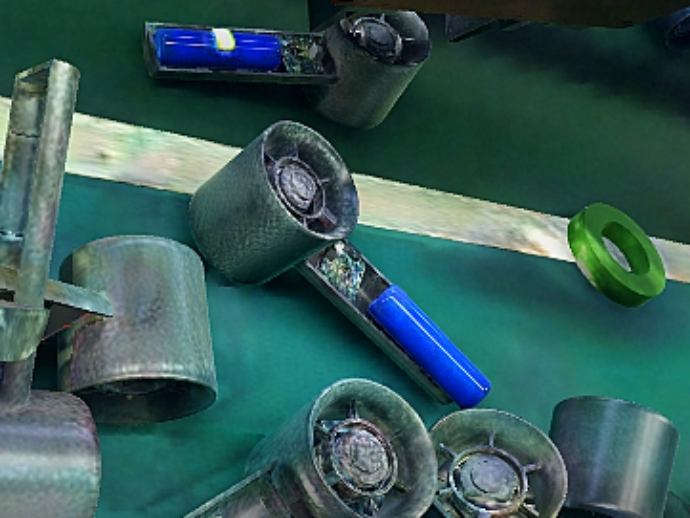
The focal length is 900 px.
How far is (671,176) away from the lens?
71.1cm

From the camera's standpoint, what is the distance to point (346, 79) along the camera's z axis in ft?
1.54

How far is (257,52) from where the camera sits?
1.466ft

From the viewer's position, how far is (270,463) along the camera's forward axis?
0.31 meters

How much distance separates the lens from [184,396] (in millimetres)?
314

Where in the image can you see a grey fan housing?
(291,178)

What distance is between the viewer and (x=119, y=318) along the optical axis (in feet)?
0.92

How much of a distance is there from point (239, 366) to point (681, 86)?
60.0cm

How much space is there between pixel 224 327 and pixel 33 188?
5.60 inches

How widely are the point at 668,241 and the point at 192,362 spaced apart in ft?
1.47

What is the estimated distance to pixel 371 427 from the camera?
32.2cm

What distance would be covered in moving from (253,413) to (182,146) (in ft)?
0.44

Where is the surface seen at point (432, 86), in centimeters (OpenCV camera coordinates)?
(5.4, -10.8, 58.3)

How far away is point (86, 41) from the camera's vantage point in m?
0.42

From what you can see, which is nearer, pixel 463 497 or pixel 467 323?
pixel 463 497

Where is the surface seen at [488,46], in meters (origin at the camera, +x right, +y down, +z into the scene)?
(0.099, -0.149, 0.658)

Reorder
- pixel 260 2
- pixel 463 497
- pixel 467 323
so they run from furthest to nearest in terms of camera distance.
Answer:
pixel 260 2 → pixel 467 323 → pixel 463 497

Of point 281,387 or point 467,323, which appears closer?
point 281,387
